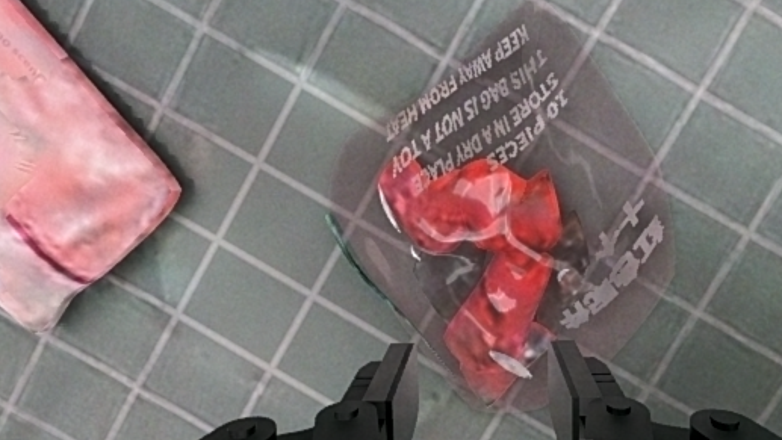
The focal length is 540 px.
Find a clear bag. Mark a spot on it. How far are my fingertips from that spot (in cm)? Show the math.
Where the fingertips would meet: pixel (482, 384), depth ≈ 14.7 cm
Clear bag: pixel (539, 153), depth ≈ 20.1 cm
Ahead = object depth - fingertip depth = 20.1 - 14.7 = 5.4 cm
Right of the fingertips ≈ 2.2 cm
Down from the fingertips ≈ -6.7 cm
Total distance = √(ahead² + right² + down²) = √(5.4² + 2.2² + (-6.7)²) = 8.9 cm
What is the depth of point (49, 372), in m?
0.24
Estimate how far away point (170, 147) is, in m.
0.23
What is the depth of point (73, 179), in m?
0.21
